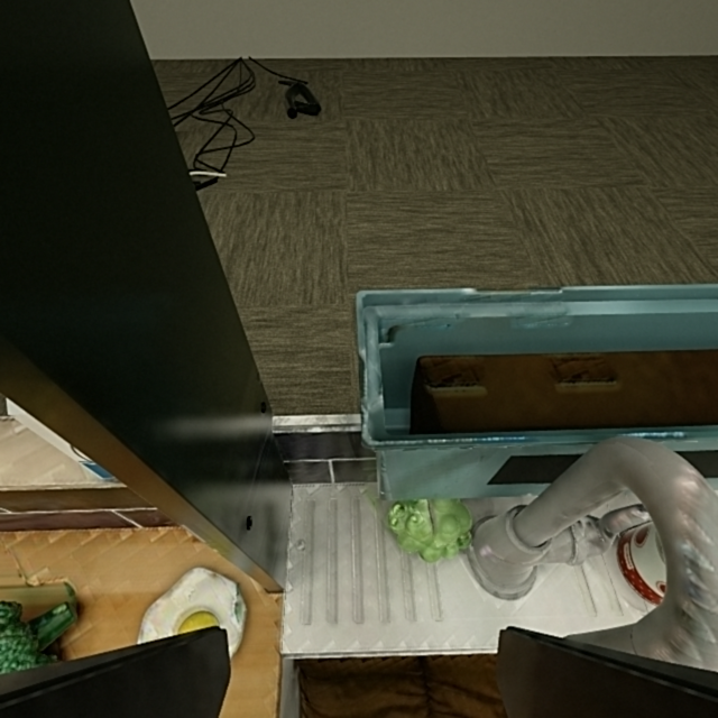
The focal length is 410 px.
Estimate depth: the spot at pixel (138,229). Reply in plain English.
Depth: 0.099 meters.
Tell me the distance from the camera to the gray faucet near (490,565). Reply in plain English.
The depth is 0.285 meters.
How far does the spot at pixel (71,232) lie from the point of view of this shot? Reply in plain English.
It's about 0.075 meters away.
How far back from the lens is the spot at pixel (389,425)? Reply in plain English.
About 0.256 meters from the camera.
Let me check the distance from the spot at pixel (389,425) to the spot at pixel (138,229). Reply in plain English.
0.188 meters or so.
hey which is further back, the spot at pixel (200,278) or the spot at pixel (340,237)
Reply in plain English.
The spot at pixel (340,237) is the more distant one.
